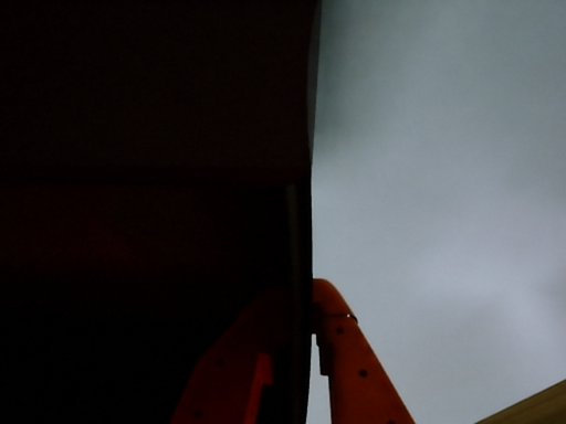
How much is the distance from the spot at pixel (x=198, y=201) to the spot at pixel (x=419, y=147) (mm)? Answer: 75
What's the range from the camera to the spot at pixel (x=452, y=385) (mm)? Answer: 283
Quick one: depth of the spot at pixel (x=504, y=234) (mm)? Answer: 178
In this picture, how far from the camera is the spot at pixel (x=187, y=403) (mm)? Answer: 77
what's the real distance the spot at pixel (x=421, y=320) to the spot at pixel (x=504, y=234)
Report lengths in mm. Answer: 68
